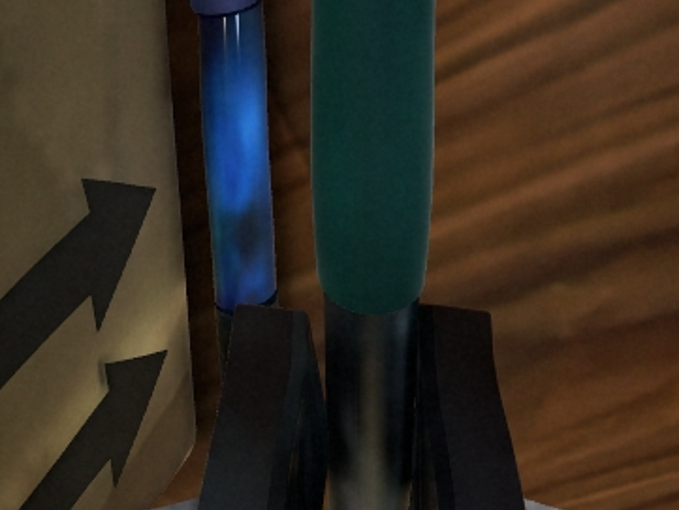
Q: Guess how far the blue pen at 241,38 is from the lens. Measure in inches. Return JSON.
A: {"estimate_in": 6.7}
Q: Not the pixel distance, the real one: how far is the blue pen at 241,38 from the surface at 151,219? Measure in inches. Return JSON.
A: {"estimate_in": 1.4}
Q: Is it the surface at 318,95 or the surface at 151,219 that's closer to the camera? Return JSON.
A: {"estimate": "surface at 318,95"}
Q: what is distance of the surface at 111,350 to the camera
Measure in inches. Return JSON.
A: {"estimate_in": 7.1}
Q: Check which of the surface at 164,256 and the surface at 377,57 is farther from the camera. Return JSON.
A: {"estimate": "surface at 164,256"}
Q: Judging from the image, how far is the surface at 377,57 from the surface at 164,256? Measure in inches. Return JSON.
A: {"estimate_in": 4.7}
